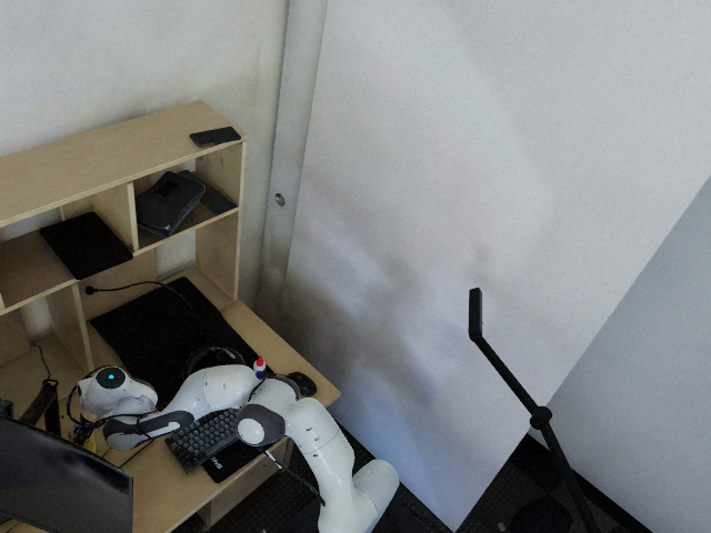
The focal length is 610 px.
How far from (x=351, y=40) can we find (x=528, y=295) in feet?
3.174

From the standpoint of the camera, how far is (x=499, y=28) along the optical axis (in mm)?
1555

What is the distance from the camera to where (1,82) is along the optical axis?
5.029 ft

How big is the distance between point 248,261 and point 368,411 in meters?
0.891

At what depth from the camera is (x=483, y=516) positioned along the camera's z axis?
2.769 m

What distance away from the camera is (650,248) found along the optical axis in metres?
1.524

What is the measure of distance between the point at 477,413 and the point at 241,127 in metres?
1.386

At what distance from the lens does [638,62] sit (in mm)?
1364

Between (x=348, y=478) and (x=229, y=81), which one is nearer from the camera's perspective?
(x=348, y=478)

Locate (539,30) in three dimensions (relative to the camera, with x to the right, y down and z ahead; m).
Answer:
(0.451, -0.579, 1.487)

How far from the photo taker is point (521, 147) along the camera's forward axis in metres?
1.654

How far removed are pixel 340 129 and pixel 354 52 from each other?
0.917 feet

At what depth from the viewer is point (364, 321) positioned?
2476mm

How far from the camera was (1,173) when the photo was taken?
5.158 feet

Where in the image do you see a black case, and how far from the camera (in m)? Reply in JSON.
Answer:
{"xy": [169, 197], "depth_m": 1.867}

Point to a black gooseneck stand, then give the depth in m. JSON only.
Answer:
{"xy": [192, 342], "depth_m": 2.205}

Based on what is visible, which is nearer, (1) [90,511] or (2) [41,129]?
(1) [90,511]

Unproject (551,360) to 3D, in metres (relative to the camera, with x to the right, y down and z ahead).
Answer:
(0.612, 0.293, 1.893)

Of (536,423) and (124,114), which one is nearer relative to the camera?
(536,423)
